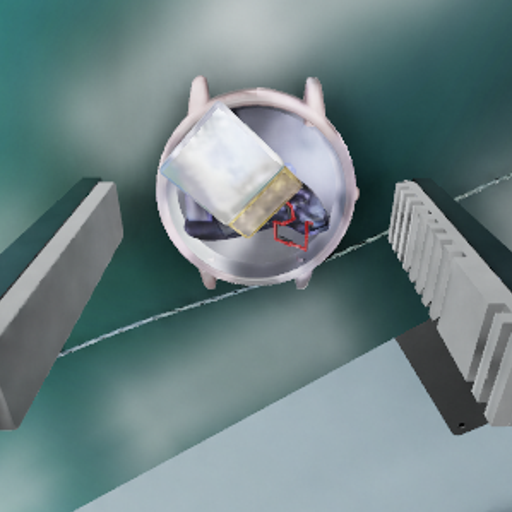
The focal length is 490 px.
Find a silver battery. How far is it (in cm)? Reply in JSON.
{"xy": [223, 165], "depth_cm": 9.9}
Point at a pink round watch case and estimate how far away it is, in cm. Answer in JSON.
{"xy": [314, 146], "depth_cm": 10.5}
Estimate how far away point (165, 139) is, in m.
0.108
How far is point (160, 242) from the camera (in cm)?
12.1
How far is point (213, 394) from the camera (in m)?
0.147
